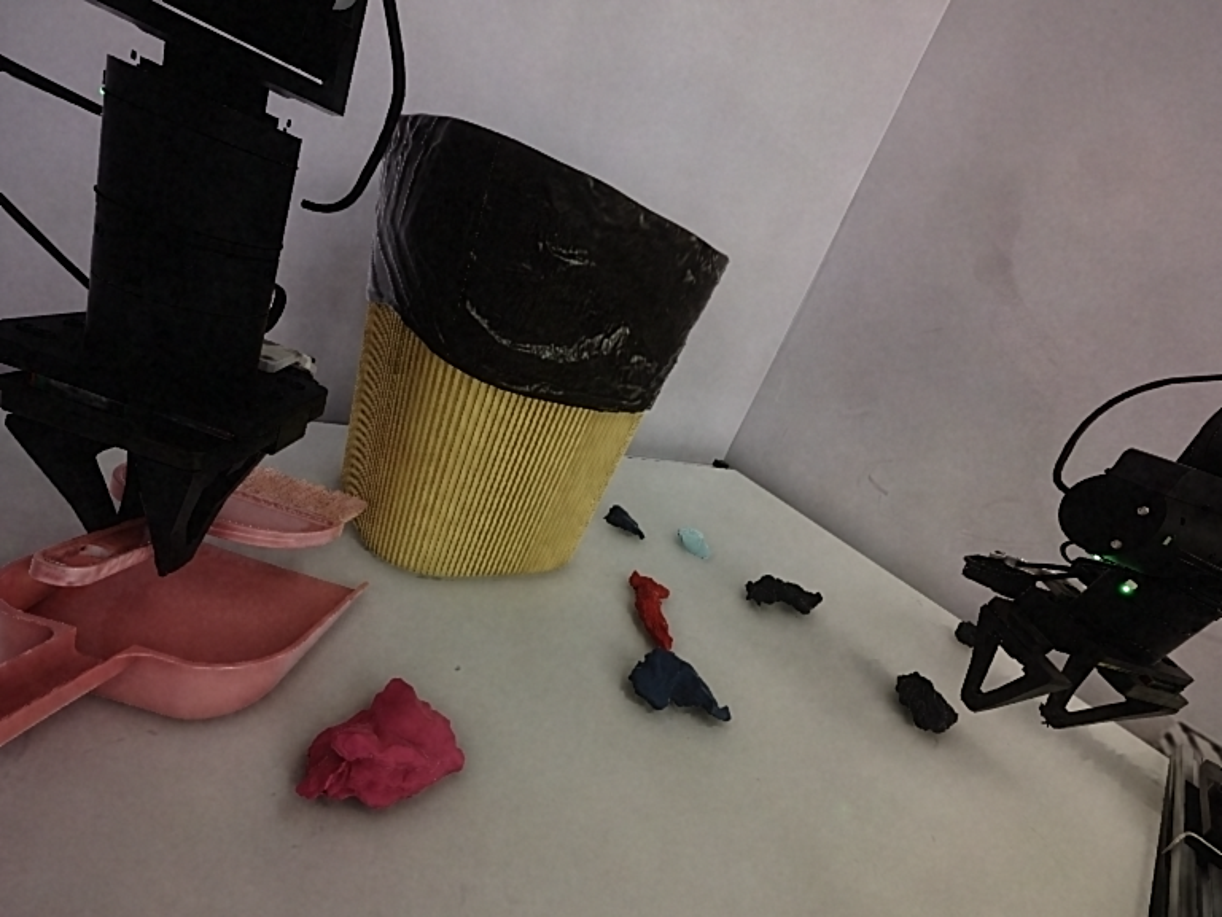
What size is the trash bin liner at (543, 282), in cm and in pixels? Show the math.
Real span ≈ 24.6 cm
Edges: (377, 199), (682, 351)
Span in the image = √((682 − 377)² + (351 − 199)²) = 341 px
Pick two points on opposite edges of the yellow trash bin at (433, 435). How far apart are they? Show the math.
Real span ≈ 22.0 cm
Edges: (350, 418), (591, 518)
Span in the image = √((591 − 350)² + (518 − 418)²) = 261 px
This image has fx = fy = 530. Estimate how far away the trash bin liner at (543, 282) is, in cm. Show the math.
Depth = focal length × real span / span in the image = 530 × 24.6 / 341 = 38.2 cm
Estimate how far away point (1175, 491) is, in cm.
30.6
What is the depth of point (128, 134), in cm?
17.3
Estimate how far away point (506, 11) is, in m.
0.54
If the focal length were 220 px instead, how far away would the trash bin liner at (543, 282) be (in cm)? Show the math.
Depth = focal length × real span / span in the image = 220 × 24.6 / 341 = 15.9 cm
